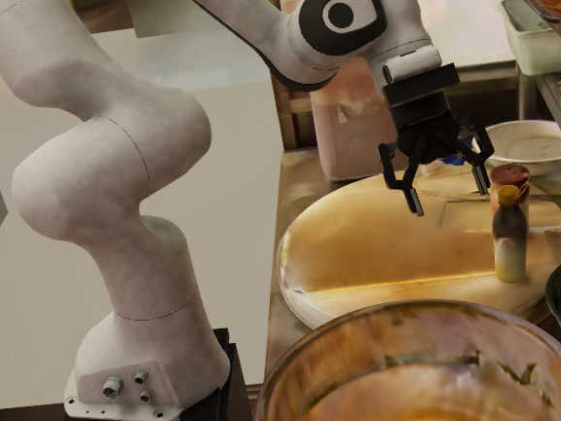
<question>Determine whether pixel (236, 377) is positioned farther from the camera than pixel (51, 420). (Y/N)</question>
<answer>N</answer>
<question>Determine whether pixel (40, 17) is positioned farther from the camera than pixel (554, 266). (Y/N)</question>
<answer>N</answer>
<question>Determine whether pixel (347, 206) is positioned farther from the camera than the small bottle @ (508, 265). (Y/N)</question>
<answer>Y</answer>
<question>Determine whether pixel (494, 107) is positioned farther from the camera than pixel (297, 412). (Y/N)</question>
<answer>Y</answer>
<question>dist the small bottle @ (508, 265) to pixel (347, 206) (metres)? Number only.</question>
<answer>0.38</answer>
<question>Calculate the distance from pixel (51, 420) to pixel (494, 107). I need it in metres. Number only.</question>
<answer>1.51</answer>
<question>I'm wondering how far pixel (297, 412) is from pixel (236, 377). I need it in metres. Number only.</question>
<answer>0.11</answer>
